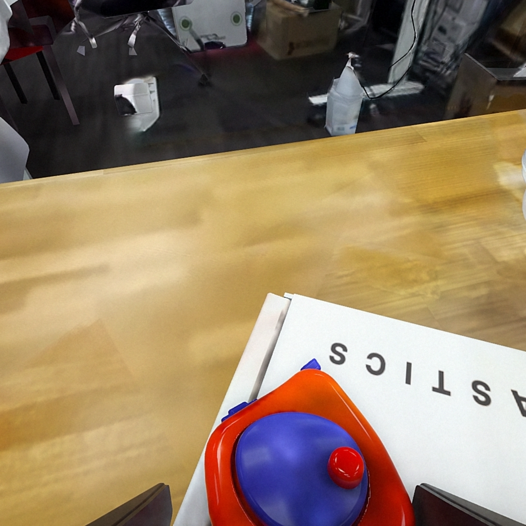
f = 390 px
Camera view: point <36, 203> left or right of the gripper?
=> left
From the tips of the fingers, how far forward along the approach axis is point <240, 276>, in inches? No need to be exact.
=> 9 inches
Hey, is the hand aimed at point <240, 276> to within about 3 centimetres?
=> no
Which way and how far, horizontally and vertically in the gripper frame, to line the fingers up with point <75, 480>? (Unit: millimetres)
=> left 117 millimetres, then down 107 millimetres
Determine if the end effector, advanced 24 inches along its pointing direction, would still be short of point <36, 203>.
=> no
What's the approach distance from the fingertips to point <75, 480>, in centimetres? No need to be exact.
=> 9 centimetres
